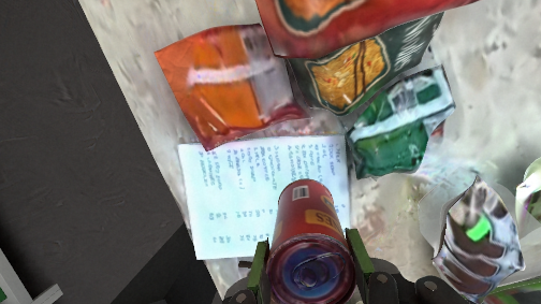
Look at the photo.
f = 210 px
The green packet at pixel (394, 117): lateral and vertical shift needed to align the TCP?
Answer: Right: 3.7 in, then up: 3.2 in
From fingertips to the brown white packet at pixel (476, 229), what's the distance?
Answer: About 7.3 in
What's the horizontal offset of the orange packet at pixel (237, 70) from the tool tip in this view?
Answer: Left: 2.7 in
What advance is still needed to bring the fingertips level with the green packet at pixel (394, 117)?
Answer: About 3.4 in
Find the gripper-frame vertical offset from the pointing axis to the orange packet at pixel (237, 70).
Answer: Up: 5.1 in
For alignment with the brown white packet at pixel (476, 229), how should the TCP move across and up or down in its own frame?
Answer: Right: 6.8 in, then down: 1.1 in
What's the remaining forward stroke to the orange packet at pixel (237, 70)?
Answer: About 3.7 in
